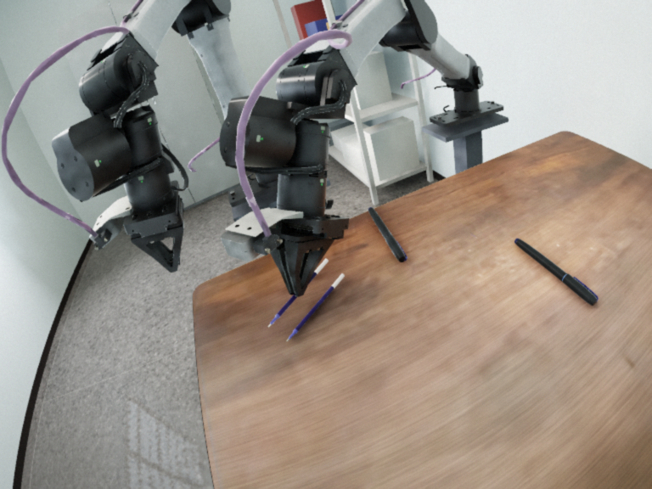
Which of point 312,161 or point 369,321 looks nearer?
point 312,161

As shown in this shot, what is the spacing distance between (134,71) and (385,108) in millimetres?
1655

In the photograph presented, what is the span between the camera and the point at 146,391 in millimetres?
1279

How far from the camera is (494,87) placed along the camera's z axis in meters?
1.191

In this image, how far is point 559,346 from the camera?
292 millimetres

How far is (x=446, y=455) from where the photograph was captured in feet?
0.821

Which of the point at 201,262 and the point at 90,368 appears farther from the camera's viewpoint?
the point at 201,262

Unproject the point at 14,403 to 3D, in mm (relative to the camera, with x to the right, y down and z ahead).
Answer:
(-1739, 889, 1150)

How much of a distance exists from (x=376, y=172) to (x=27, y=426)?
2.572 m

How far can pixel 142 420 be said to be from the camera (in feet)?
3.795

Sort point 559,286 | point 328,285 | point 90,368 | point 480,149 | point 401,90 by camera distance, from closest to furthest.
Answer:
1. point 559,286
2. point 328,285
3. point 480,149
4. point 90,368
5. point 401,90

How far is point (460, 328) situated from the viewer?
35.4 centimetres

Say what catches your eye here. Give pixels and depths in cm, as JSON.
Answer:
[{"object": "black pen barrel", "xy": [525, 247], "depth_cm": 40.5}, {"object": "black pen cap", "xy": [592, 297], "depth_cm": 30.7}]

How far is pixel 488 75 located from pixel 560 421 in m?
1.380

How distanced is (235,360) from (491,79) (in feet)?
4.611

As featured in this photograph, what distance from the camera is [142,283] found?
1984 millimetres

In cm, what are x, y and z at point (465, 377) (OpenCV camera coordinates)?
(14.3, 13.6, 30.6)

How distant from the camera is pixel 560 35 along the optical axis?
0.754m
